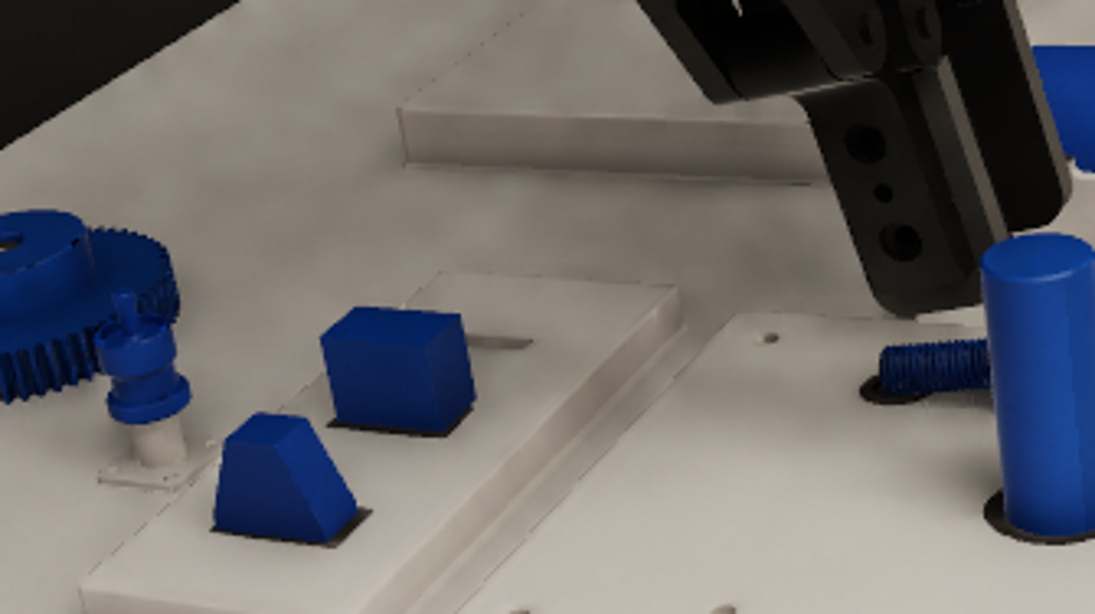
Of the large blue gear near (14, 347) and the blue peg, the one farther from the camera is the large blue gear.
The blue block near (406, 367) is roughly 0.024 m across.
